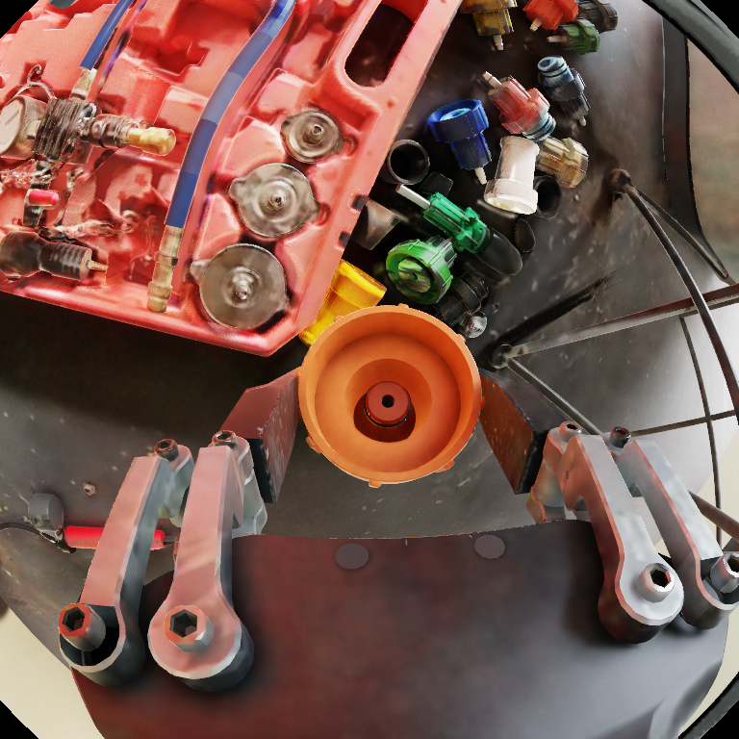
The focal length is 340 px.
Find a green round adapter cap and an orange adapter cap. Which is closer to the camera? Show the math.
Green round adapter cap: pixel (408, 263), depth ≈ 28.0 cm
Orange adapter cap: pixel (352, 388), depth ≈ 13.4 cm
Compare the depths: 13.4 < 28.0
Closer to the camera: orange adapter cap
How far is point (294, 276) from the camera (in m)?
0.264
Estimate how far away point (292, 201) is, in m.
0.227
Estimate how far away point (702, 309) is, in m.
0.189
